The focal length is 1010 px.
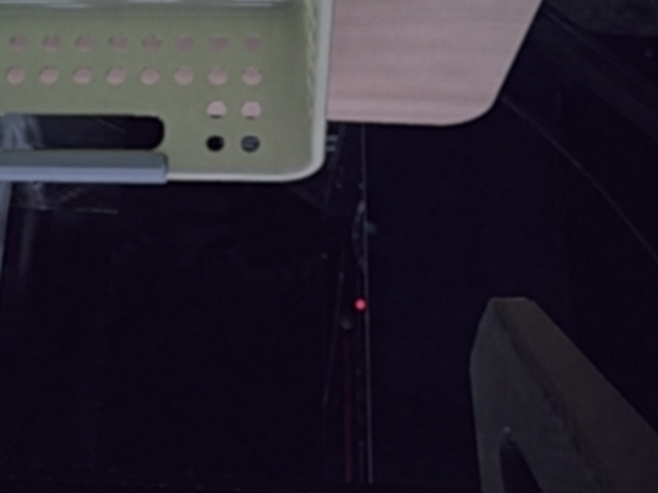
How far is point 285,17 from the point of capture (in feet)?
1.443

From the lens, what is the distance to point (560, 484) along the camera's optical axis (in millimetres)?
98

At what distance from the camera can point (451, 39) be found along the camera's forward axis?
476 millimetres

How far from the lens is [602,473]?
0.298 feet

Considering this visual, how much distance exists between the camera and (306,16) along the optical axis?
407 millimetres

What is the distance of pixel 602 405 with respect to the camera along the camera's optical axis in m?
0.101

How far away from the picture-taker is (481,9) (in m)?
0.455

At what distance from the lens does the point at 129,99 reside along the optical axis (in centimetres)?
42.9

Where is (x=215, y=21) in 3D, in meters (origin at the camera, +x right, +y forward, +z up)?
(-0.050, 0.440, 0.099)

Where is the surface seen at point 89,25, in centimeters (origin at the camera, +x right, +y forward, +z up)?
(-10.6, 43.7, 9.8)

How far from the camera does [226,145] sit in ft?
1.397

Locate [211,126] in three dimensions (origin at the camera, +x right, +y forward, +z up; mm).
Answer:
(-50, 428, 51)
